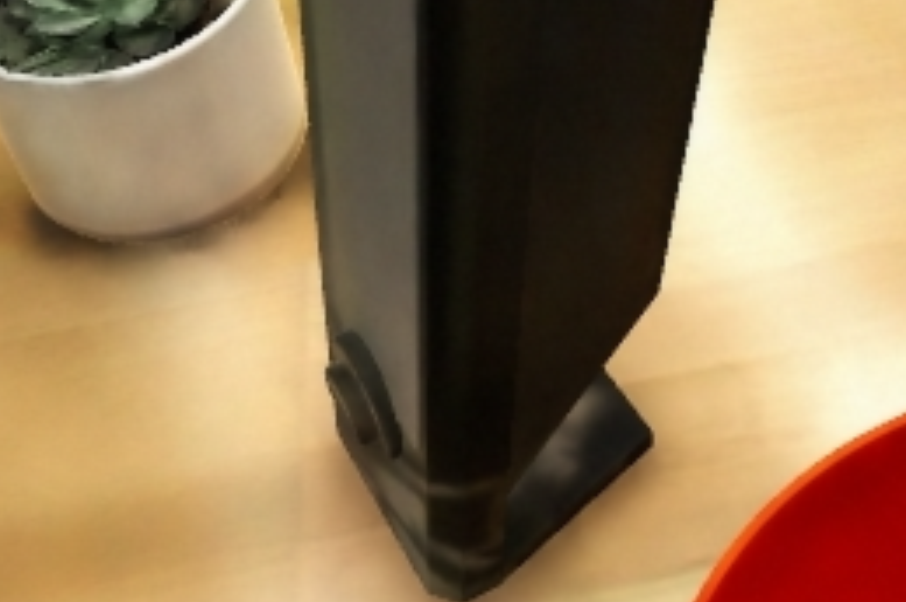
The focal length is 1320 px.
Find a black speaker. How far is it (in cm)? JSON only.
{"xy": [446, 183], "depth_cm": 19.3}
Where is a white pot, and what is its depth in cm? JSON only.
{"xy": [57, 47], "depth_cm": 31.7}
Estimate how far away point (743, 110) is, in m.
0.363
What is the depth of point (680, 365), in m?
0.311
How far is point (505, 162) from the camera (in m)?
0.190
